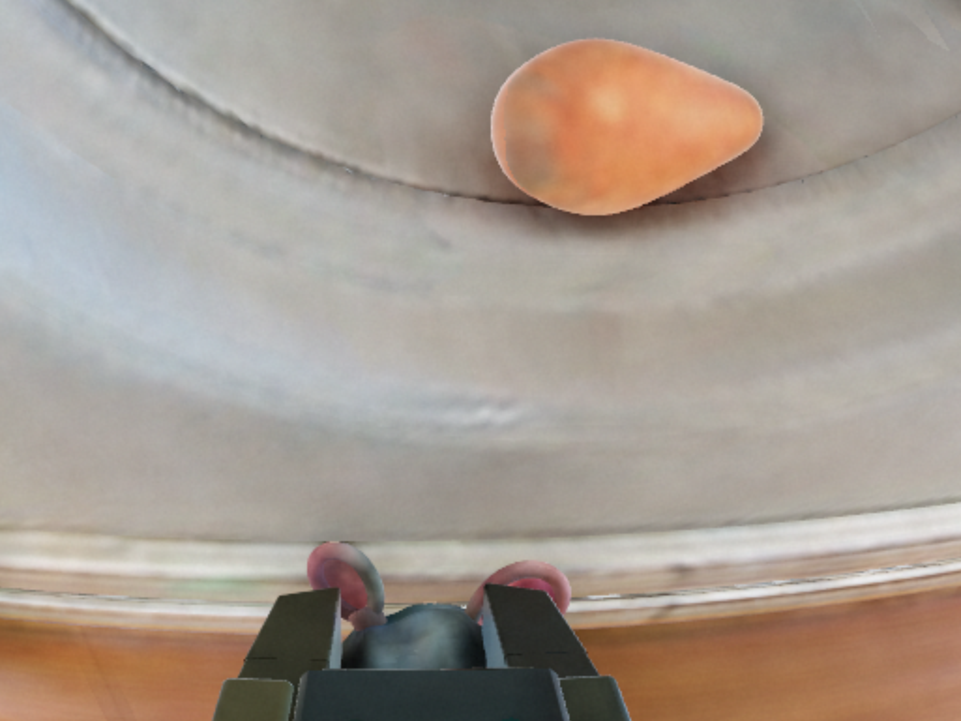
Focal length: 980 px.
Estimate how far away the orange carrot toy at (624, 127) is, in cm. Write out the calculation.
Actual size ≈ 3.1 cm
Endpoints: (581, 39), (659, 196)
Apparent size = √((659 - 581)² + (196 - 39)²) = 175 px
Distance = focal length × actual size / apparent size = 980 × 3.1 / 175 = 17.4 cm
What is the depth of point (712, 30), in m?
0.211
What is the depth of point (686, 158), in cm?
16.8
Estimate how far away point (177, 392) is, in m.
0.158
